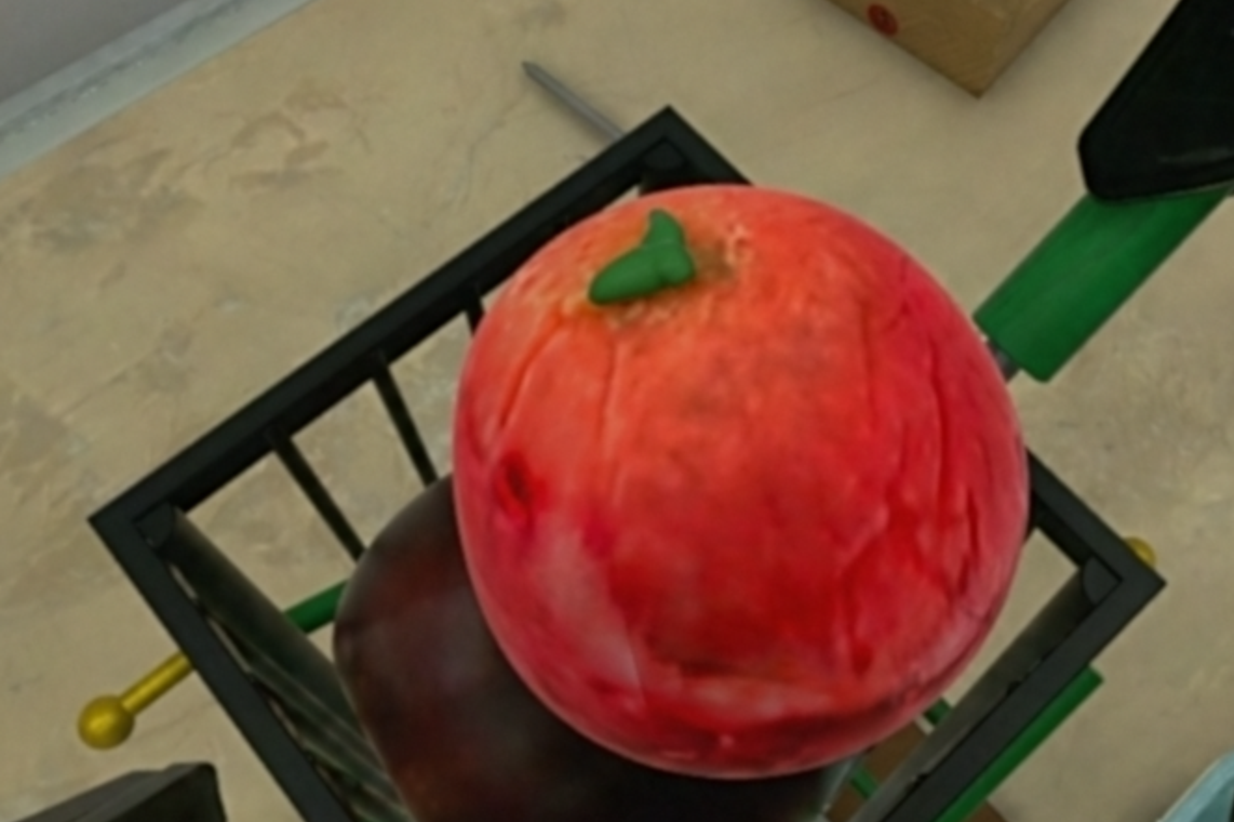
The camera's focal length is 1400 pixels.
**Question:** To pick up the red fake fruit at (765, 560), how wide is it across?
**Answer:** 2.4 in

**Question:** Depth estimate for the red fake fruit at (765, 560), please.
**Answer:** 5.2 in

